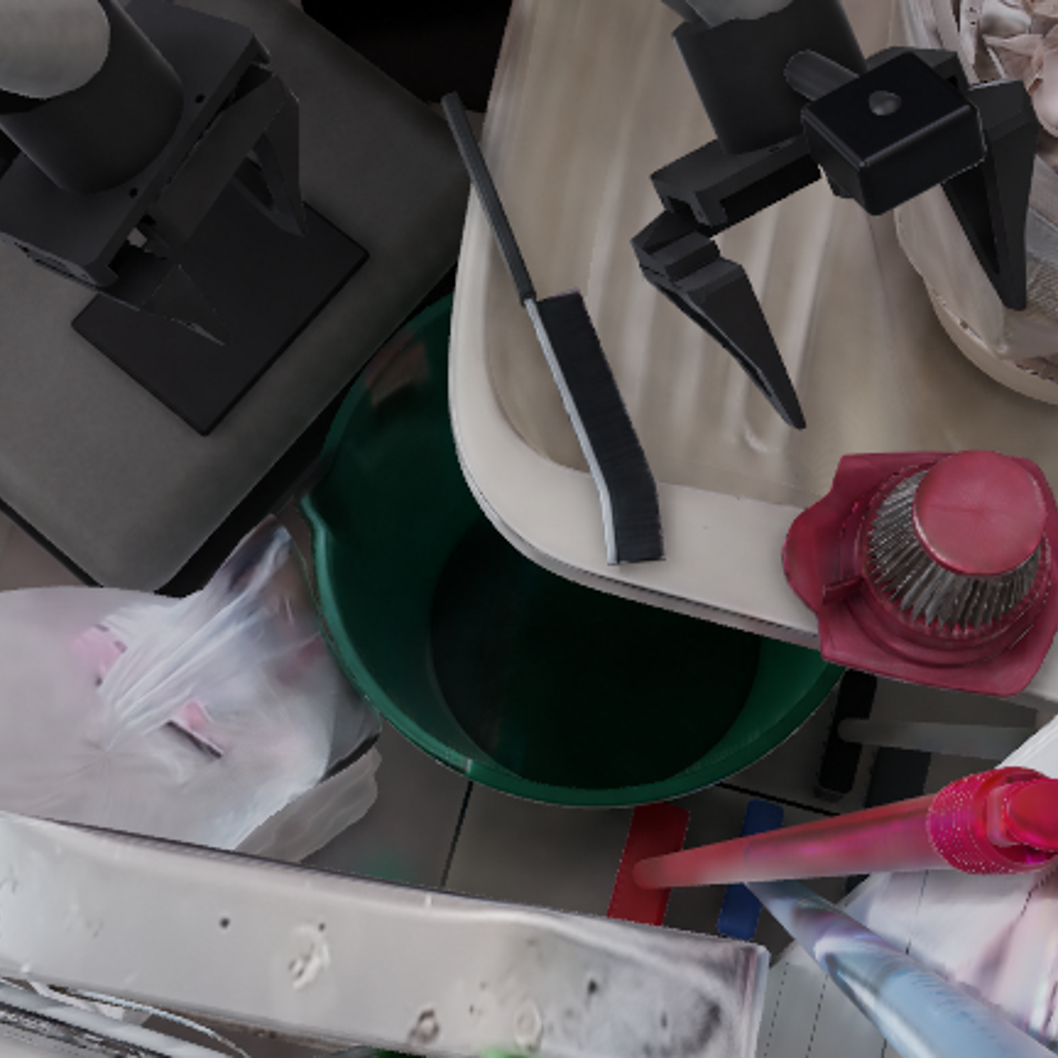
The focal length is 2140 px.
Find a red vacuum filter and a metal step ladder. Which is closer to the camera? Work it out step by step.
Red vacuum filter: pixel (912, 549), depth: about 80.4 cm
Metal step ladder: pixel (562, 997), depth: about 59.8 cm
Comparison: 59.8 < 80.4
Closer to the camera: metal step ladder
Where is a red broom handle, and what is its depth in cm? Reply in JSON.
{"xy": [890, 836], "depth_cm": 66.3}
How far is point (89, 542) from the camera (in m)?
1.674
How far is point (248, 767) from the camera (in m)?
1.413
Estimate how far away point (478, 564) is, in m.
1.825
